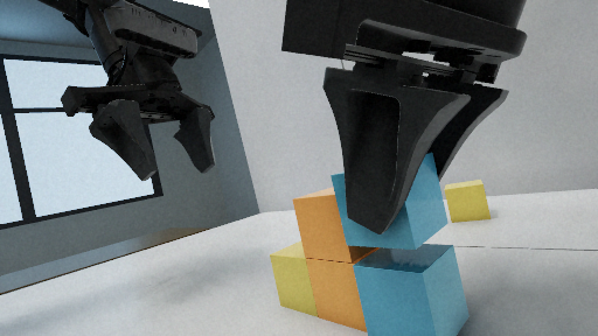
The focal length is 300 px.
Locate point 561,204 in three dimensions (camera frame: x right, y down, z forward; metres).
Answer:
(0.287, 0.040, 0.325)

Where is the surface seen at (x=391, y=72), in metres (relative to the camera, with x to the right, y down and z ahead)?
(0.032, -0.033, 0.102)

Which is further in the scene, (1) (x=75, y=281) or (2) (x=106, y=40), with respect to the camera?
(1) (x=75, y=281)

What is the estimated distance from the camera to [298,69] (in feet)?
2.187

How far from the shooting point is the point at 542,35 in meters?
0.366

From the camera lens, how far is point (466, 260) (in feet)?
0.769

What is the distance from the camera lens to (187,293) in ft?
0.989

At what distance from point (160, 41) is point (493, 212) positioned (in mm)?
401

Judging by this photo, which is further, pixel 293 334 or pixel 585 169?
pixel 585 169

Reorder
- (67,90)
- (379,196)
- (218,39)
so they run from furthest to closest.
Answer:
(218,39)
(67,90)
(379,196)

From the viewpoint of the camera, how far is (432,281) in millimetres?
140

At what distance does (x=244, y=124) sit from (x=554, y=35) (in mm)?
681

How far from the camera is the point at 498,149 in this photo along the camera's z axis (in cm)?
42.3

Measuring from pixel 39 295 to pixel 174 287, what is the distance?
26.7 cm

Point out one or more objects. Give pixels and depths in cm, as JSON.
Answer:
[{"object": "orange block", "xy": [331, 274], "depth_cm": 18.1}, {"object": "yellow block", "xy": [293, 254], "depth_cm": 21.0}]

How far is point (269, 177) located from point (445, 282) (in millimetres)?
689

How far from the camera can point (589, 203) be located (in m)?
0.308

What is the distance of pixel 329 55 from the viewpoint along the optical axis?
0.075 meters
